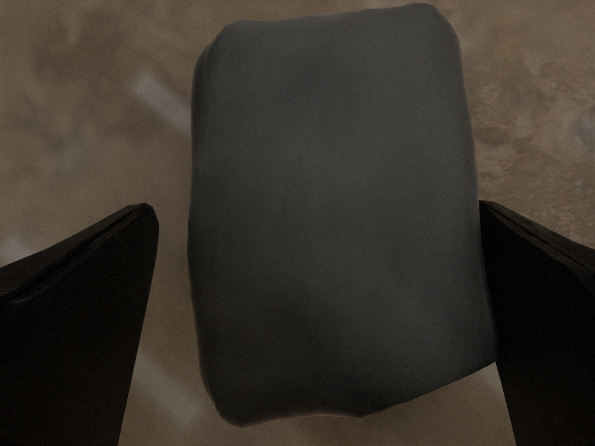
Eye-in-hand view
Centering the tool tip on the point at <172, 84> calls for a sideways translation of 6.5 cm left.
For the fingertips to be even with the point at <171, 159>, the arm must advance 8.8 cm.
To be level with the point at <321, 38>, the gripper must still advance 2.9 cm.
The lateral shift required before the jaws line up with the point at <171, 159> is 6.4 cm left.
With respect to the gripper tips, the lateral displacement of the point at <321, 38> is 0.2 cm right.
